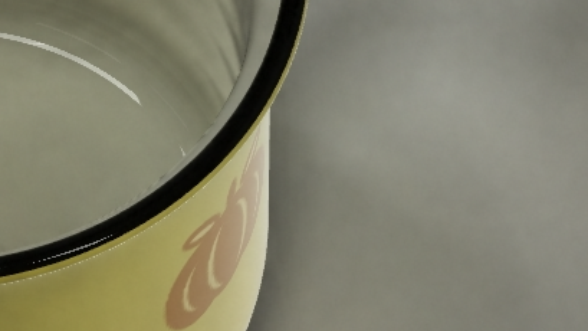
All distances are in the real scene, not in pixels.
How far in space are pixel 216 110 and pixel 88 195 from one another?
0.88 inches

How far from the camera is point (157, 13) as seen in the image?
58.4 cm

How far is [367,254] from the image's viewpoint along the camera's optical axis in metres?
0.59

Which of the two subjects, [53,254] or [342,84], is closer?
[53,254]

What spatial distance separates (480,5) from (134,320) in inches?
4.33

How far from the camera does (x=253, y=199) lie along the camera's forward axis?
54.3cm

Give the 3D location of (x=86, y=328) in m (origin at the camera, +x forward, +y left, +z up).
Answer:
(0.521, 0.027, -0.021)

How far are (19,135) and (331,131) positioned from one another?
1.86 inches

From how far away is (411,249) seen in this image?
593mm

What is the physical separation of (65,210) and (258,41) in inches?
3.20

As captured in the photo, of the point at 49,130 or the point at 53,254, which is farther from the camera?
the point at 49,130

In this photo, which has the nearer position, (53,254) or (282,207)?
(53,254)

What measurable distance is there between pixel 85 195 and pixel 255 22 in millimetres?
77

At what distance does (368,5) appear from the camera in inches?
24.16

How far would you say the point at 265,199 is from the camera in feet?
1.83

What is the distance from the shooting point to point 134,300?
0.52m

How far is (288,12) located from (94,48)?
92 mm

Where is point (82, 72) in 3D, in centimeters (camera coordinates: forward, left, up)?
(59.7, 3.1, 1.4)

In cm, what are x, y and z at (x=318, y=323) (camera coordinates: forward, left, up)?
(58.7, -0.4, -2.3)

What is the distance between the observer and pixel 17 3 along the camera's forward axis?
1.962ft

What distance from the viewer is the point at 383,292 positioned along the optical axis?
1.934 ft
